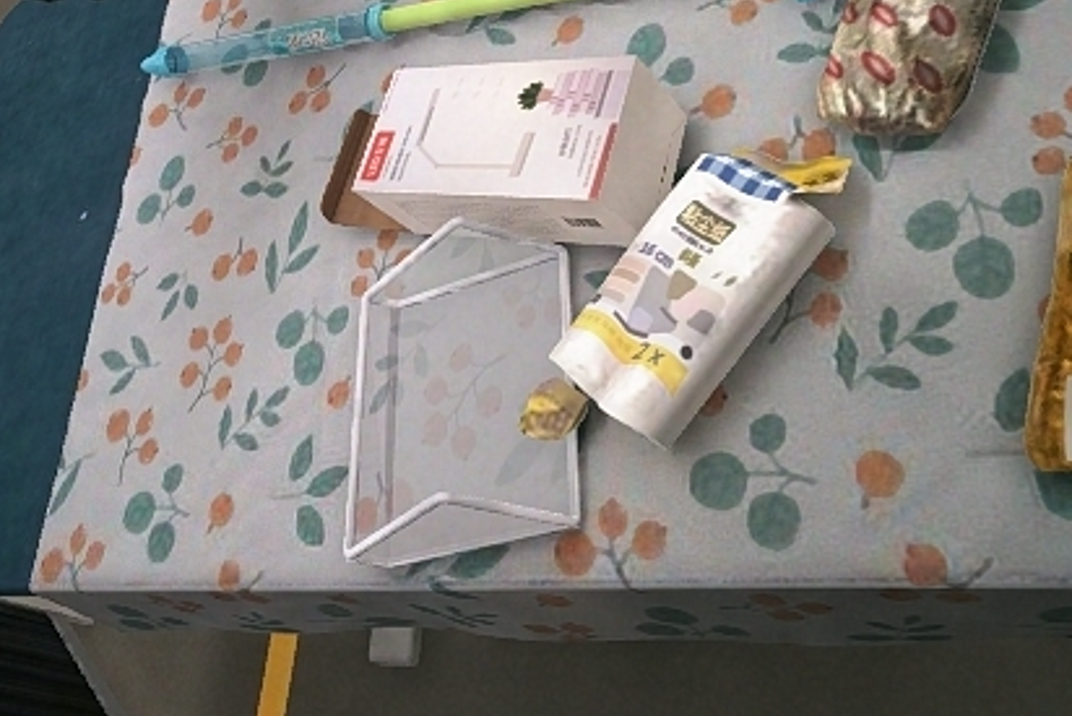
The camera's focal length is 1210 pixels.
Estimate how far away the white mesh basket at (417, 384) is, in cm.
77.3
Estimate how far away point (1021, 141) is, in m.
0.686
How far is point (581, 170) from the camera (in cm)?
74.8
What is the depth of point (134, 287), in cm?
109.3
